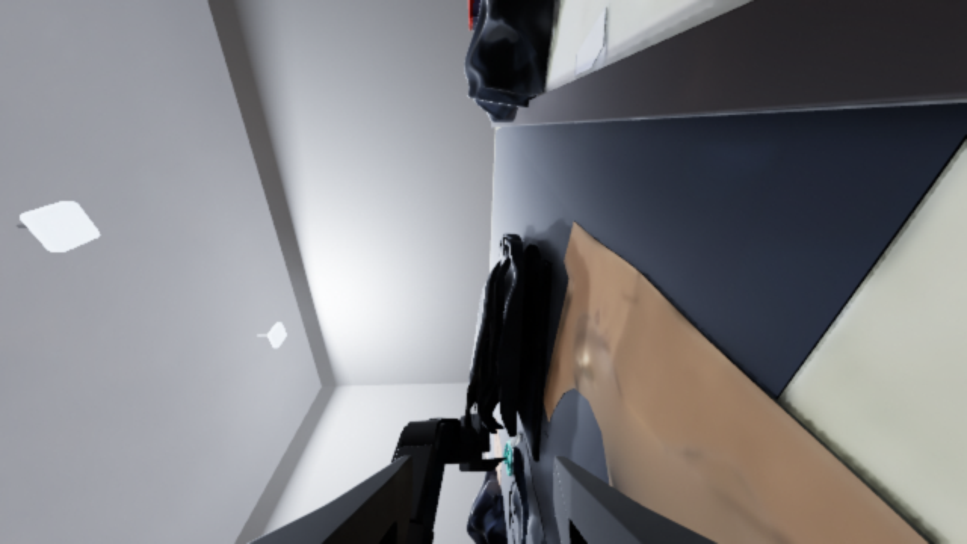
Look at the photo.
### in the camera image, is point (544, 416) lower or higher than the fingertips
higher

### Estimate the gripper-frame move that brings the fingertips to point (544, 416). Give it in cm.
9.0 cm to the right, then 16.8 cm down, then 34.2 cm forward

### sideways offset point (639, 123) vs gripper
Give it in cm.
10.4 cm to the right

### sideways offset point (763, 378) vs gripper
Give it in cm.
10.9 cm to the right

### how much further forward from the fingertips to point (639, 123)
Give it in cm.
about 11.9 cm

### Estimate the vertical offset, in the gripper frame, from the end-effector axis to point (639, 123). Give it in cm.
15.2 cm up

